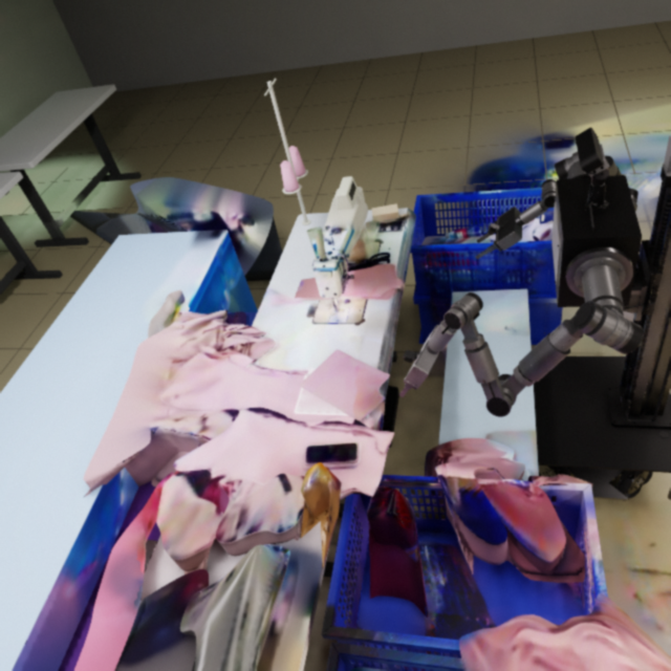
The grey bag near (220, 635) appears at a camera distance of 1.3 m.
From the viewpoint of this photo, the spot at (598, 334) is 1.3 m away.
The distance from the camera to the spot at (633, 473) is 2.1 m.
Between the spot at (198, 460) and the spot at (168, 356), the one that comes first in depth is the spot at (198, 460).
